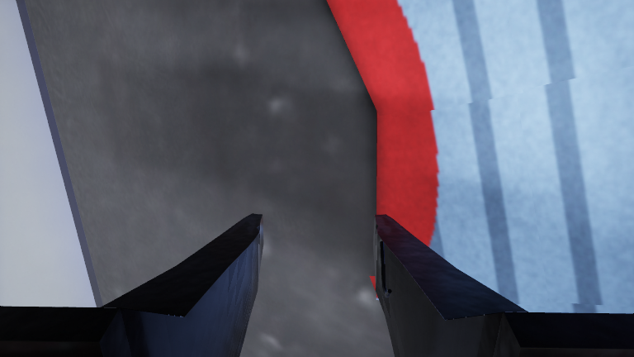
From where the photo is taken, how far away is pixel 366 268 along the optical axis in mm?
220

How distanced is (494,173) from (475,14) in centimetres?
5.6

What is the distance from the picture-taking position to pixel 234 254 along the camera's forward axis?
0.106 m

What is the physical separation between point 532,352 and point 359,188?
6.13 inches

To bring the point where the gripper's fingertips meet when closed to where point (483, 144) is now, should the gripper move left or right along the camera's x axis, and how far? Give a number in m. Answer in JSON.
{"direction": "right", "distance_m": 0.059}

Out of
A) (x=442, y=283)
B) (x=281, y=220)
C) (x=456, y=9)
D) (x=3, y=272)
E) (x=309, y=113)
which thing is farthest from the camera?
(x=3, y=272)

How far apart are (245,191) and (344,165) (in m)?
0.067

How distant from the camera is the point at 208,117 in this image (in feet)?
0.828

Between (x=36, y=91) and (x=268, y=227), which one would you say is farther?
(x=36, y=91)

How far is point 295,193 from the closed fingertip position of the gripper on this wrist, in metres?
0.096

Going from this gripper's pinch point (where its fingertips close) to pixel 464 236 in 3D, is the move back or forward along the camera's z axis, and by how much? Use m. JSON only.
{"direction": "forward", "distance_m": 0.044}

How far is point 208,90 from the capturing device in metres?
0.246

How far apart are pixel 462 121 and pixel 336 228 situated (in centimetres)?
8.3

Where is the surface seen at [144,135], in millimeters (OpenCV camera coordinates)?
(-108, -27, 290)

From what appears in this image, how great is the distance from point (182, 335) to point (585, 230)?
0.137m

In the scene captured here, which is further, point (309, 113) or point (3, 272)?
point (3, 272)

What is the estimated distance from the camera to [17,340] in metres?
0.056

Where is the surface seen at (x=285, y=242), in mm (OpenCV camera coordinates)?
(-17, 34, 247)

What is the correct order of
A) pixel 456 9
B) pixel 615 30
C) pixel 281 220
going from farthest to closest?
pixel 281 220 → pixel 456 9 → pixel 615 30

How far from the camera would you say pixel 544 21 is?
14.6cm

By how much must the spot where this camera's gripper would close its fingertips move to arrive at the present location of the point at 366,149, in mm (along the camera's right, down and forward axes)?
(21, -29, 64)

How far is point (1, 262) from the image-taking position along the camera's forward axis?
0.331m

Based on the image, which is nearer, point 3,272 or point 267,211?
point 267,211

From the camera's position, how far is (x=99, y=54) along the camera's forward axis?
29.2cm

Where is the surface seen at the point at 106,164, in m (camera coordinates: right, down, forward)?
(-0.147, -0.010, 0.325)

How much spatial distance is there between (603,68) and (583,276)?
0.070 meters

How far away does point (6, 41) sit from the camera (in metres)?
0.323
